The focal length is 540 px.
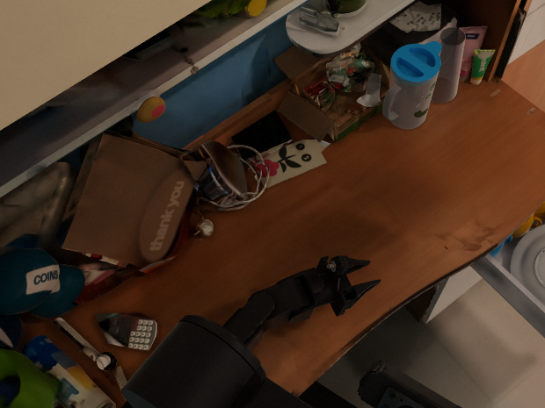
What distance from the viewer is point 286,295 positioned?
0.981 meters

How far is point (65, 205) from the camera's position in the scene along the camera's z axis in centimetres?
118.9

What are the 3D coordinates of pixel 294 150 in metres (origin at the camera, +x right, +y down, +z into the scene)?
(0.057, -0.136, 1.371)

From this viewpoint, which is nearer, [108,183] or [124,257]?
[108,183]

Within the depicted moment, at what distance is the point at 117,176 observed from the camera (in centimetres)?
113.4

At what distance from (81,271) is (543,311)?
40.76 inches

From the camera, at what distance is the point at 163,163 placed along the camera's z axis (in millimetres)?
1152

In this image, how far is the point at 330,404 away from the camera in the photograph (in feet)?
5.217

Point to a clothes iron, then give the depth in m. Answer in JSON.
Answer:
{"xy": [212, 162], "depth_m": 1.146}

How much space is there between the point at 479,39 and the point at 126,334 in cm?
107.3

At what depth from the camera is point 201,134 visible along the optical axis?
55.30 inches

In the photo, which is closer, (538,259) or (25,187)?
(25,187)

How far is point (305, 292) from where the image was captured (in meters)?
1.015

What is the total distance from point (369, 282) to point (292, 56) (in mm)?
635

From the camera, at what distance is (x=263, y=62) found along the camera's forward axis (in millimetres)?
1347

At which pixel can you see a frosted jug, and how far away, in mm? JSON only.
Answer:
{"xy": [404, 114], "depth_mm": 1304}

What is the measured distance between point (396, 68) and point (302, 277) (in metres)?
0.529

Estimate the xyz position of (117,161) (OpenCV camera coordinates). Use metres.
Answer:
(-0.322, -0.088, 1.122)

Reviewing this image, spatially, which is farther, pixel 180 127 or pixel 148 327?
pixel 180 127

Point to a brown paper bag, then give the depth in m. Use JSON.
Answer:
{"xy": [118, 206], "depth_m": 1.161}
